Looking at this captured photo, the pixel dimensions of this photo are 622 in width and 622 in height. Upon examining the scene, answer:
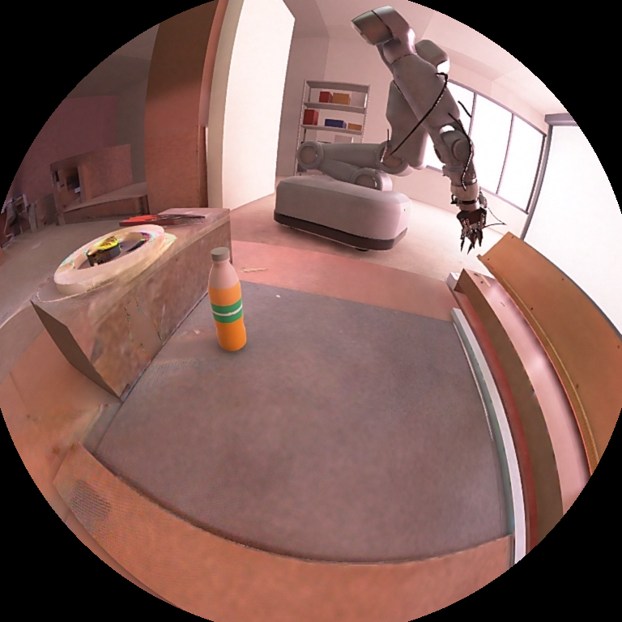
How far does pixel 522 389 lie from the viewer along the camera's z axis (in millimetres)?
319

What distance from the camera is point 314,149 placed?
861 millimetres

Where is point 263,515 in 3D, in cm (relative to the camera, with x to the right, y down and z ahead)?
(-6.0, 25.8, 19.5)

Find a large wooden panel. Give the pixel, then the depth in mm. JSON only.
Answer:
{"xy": [539, 283], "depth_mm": 448}

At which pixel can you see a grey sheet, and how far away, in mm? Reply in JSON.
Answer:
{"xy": [321, 390], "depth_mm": 363}

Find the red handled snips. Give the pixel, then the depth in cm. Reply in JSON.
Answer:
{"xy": [182, 217], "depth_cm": 44.7}

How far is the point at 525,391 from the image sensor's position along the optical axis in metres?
0.310

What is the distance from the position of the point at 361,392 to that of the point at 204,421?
0.264 metres

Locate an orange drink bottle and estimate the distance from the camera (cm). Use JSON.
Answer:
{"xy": [229, 327], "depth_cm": 36.4}

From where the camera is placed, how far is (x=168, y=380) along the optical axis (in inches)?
13.00

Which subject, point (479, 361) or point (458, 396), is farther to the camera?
point (479, 361)

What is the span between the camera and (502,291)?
61.4 centimetres

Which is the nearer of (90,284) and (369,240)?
(90,284)

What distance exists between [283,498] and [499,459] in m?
0.386

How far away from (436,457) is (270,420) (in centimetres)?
27.4

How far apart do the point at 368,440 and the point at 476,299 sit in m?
0.591

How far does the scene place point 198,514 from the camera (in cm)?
17.6

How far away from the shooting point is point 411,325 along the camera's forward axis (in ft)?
1.720

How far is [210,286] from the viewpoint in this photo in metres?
0.318

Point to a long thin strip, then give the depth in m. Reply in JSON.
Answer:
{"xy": [493, 401], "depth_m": 0.331}

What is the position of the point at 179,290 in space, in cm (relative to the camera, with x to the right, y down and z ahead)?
(-28.5, -4.5, 42.8)
